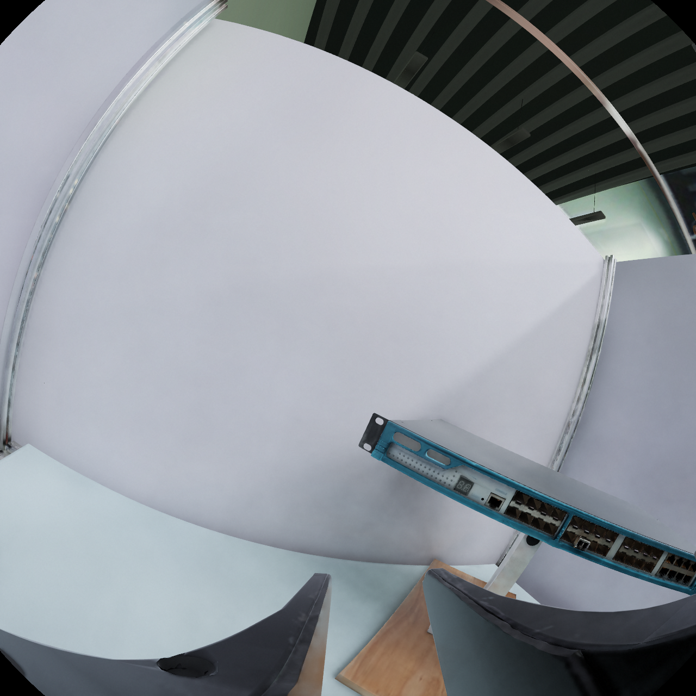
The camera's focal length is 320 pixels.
From the lens, the surface at <374, 449> is about 12.6 inches away.
The distance between the lens and the surface at <410, 634> is 13.2 inches.
The straight-line distance between the surface at <547, 474> and the surface at <551, 514> is 7.0 inches.
For the surface at <547, 474> versus the surface at <534, 533>, closer to the camera is the surface at <534, 533>.
The depth of the surface at <551, 514> is 8.9 inches.
Of the surface at <415, 60> and the surface at <593, 492>, the camera is closer to the surface at <593, 492>.
